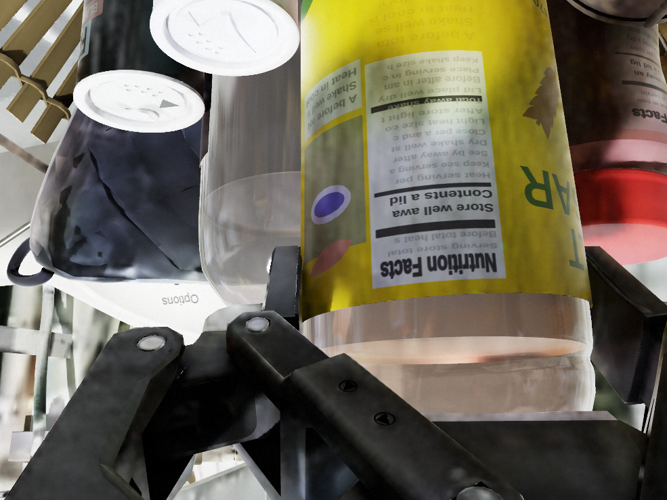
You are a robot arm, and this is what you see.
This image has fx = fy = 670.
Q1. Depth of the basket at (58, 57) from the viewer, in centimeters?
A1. 25 cm

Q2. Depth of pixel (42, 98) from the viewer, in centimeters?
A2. 26 cm

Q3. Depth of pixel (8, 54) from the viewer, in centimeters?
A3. 23 cm

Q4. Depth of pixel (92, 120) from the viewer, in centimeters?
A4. 27 cm

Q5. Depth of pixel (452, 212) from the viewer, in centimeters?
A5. 13 cm

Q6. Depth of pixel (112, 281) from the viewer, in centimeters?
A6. 32 cm

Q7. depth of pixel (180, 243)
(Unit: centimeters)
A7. 34 cm

